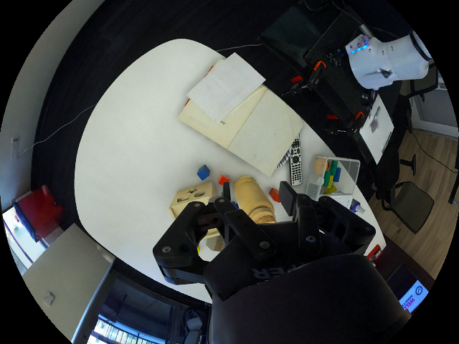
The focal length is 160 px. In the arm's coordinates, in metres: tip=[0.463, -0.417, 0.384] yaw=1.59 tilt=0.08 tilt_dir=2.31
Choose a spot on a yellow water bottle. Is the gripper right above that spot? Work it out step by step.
Yellow water bottle: at (248, 197)
Spot straight below the gripper: (228, 145)
Offset right in the image: about 0.044 m
Offset up in the image: about -0.126 m
Image right, in the arm's axes = (cos(yaw), sin(yaw)) = (cos(1.59), sin(1.59)) = (-0.019, 1.000)
Image up, in the arm's axes = (-sin(yaw), cos(yaw)) = (-1.000, -0.019)
Move = offset right * image right + offset up * image up = 0.044 * (-0.019, 1.000) + (-0.126) * (-1.000, -0.019) = (0.125, 0.046) m
Goal = tip + move = (0.463, -0.417) + (0.125, 0.046) = (0.588, -0.371) m
Distance to move = sqrt(0.125^2 + 0.046^2) = 0.133 m
Lined up (within 0.02 m)? 0.133 >= 0.02, so no
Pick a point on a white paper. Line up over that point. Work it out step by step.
White paper: at (229, 92)
Spot straight below the gripper: (228, 145)
Offset right in the image: about 0.006 m
Offset up in the image: about 0.171 m
Image right, in the arm's axes = (cos(yaw), sin(yaw)) = (cos(1.59), sin(1.59)) = (-0.019, 1.000)
Image up, in the arm's axes = (-sin(yaw), cos(yaw)) = (-1.000, -0.019)
Move = offset right * image right + offset up * image up = 0.006 * (-0.019, 1.000) + 0.171 * (-1.000, -0.019) = (-0.171, 0.003) m
Goal = tip + move = (0.463, -0.417) + (-0.171, 0.003) = (0.292, -0.414) m
Distance to move = sqrt((-0.171)^2 + 0.003^2) = 0.171 m
Lined up before the move (within 0.02 m)? 0.171 >= 0.02, so no
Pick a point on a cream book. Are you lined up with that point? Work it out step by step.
Cream book: at (270, 137)
Spot straight below the gripper: (228, 145)
Offset right in the image: about 0.136 m
Offset up in the image: about 0.024 m
Image right, in the arm's axes = (cos(yaw), sin(yaw)) = (cos(1.59), sin(1.59)) = (-0.019, 1.000)
Image up, in the arm's axes = (-sin(yaw), cos(yaw)) = (-1.000, -0.019)
Move = offset right * image right + offset up * image up = 0.136 * (-0.019, 1.000) + 0.024 * (-1.000, -0.019) = (-0.027, 0.136) m
Goal = tip + move = (0.463, -0.417) + (-0.027, 0.136) = (0.436, -0.281) m
Distance to move = sqrt((-0.027)^2 + 0.136^2) = 0.139 m
Lined up (within 0.02 m)? 0.139 >= 0.02, so no
